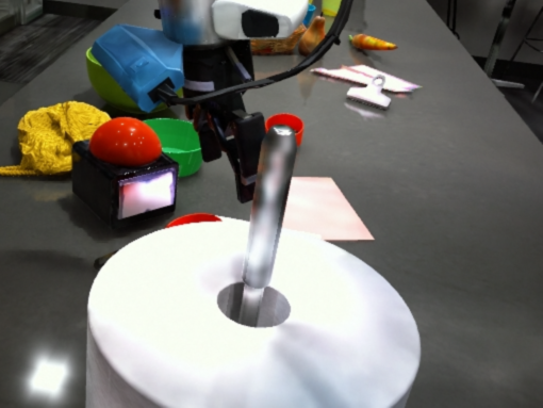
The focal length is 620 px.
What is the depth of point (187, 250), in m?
0.362
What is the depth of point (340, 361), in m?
0.292
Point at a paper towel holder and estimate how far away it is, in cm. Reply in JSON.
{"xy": [258, 268], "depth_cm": 30.3}
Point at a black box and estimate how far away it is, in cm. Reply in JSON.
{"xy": [122, 189], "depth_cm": 73.5}
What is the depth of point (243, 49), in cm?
56.1
